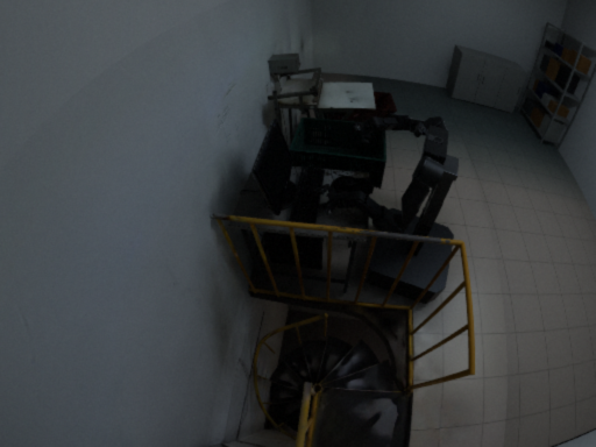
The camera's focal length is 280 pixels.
What's the camera's distance to the surface at (389, 103)? (in m)

Roughly 2.45 metres from the viewpoint.

Answer this for the image: the yellow metal railing at (220, 218) closer to the camera than the surface at (318, 182)?

Yes

I need to know which of the black monitor at (274, 187) and the surface at (248, 137) is farther from the camera.

the surface at (248, 137)

Check: the surface at (410, 320) nearer than 4.2 metres to camera?

Yes

distance from camera to the surface at (356, 307)? (in m)

Depth: 1.93 metres.

Does the camera see the surface at (473, 295) at a greater distance than the surface at (314, 433)?

Yes

Distance from the black monitor at (274, 187) to the yellow metal railing at (220, 218)? (in m)

0.30 metres or so.

